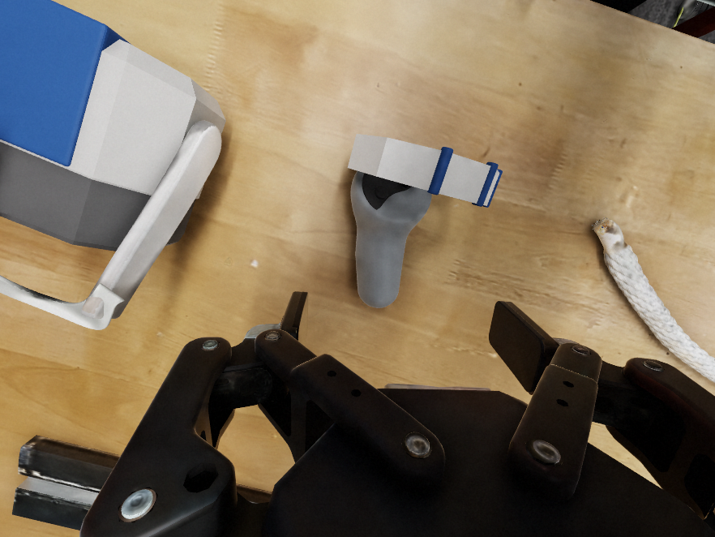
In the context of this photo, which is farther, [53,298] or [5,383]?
[5,383]

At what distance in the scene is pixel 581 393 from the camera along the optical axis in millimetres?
87

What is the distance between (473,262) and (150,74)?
0.242 meters

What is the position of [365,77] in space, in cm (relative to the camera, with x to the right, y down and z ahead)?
(0.5, -13.8, 23.5)

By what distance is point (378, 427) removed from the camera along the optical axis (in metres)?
0.070

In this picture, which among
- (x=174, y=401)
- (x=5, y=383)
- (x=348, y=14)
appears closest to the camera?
(x=174, y=401)

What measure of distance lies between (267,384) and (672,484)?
0.115 m

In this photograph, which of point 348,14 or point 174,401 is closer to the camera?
point 174,401

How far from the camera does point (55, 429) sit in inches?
10.77

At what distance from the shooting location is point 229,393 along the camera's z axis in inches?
3.93

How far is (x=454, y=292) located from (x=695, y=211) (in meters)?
0.197

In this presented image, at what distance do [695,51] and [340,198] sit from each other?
0.903 feet

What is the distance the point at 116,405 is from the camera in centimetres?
27.3

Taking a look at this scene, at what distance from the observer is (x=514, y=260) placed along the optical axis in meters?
0.271

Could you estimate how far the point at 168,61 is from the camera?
22.2 centimetres

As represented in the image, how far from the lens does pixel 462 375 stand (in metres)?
0.289

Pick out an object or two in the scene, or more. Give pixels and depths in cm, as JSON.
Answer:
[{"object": "blue white block", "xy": [17, 134], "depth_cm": 13.9}, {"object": "hand controller", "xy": [383, 168], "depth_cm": 17.1}, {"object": "white rope", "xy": [637, 285], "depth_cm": 26.4}]

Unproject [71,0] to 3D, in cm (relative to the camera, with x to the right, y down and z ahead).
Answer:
(-19.8, -18.5, 21.0)
